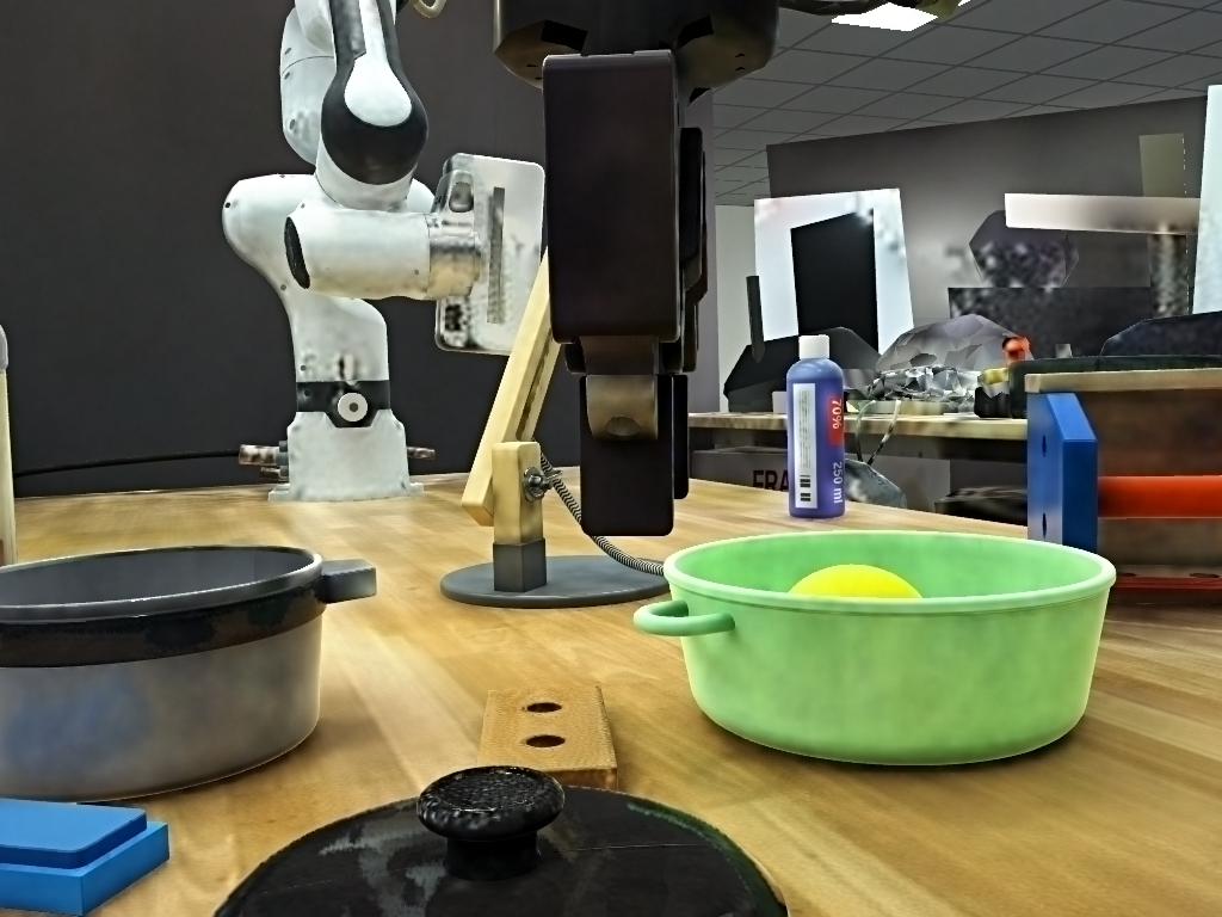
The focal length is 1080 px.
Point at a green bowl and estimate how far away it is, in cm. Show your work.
Location: (841, 700)
Edges: (681, 641), (1096, 653)
Apparent span = √((1096 − 681)² + (653 − 641)²) = 415 px
Actual span ≈ 13.2 cm
Depth = focal length × actual span / apparent span = 1080 × 13.2 / 415 = 34.4 cm
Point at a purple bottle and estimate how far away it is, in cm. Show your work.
Location: (807, 408)
Edges: (814, 359), (817, 519)
Apparent span = √((817 − 814)² + (519 − 359)²) = 160 px
Actual span ≈ 14.2 cm
Depth = focal length × actual span / apparent span = 1080 × 14.2 / 160 = 95.8 cm
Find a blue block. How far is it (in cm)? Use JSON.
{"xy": [34, 839], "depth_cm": 26.1}
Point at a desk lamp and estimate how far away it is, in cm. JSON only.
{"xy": [593, 582], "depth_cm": 63.2}
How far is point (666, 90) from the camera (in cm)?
21.6
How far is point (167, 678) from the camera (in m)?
0.322
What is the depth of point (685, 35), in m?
0.261
